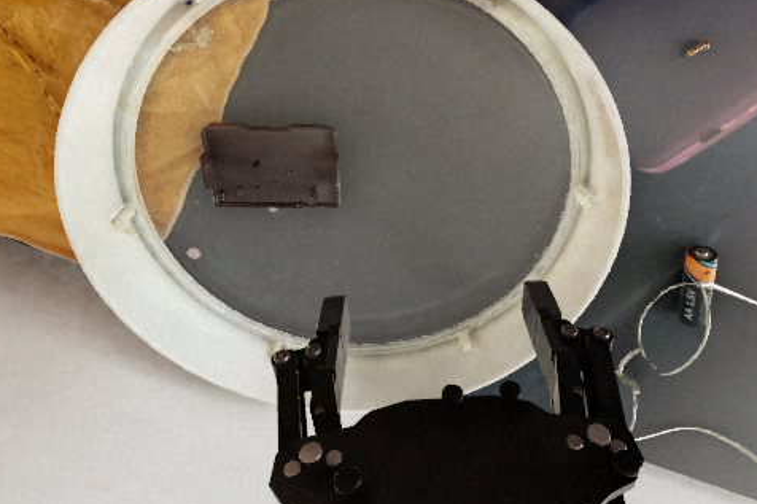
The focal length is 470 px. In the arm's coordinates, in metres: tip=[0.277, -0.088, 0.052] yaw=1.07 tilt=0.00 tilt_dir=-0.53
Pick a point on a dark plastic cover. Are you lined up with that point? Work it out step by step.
Dark plastic cover: at (309, 159)
Where the gripper would land: (427, 227)
Gap right in the image: about -0.049 m
Gap up in the image: about 0.044 m
Image right, in the arm's axes = (cos(yaw), sin(yaw)) = (cos(1.07), sin(1.07)) = (0.480, 0.877)
Image up, in the arm's axes = (-sin(yaw), cos(yaw)) = (-0.877, 0.480)
Move = gap right * image right + gap up * image up = -0.049 * (0.480, 0.877) + 0.044 * (-0.877, 0.480) = (-0.062, -0.022) m
Target = tip + move = (0.277, -0.088) + (-0.062, -0.022) = (0.215, -0.110) m
Length of the move = sqrt((-0.062)^2 + (-0.022)^2) = 0.066 m
Lined up (within 0.02 m)? 0.066 >= 0.02, so no
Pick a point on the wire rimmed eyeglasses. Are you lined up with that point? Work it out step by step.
Wire rimmed eyeglasses: at (670, 315)
Where the gripper would land: (427, 227)
Gap right in the image: about 0.126 m
Gap up in the image: about -0.060 m
Image right, in the arm's axes = (cos(yaw), sin(yaw)) = (cos(1.07), sin(1.07)) = (0.480, 0.877)
Image up, in the arm's axes = (-sin(yaw), cos(yaw)) = (-0.877, 0.480)
Move = gap right * image right + gap up * image up = 0.126 * (0.480, 0.877) + (-0.060) * (-0.877, 0.480) = (0.113, 0.082) m
Target = tip + move = (0.277, -0.088) + (0.113, 0.082) = (0.390, -0.006) m
Length of the move = sqrt(0.113^2 + 0.082^2) = 0.140 m
Lined up (within 0.02 m)? 0.140 >= 0.02, so no
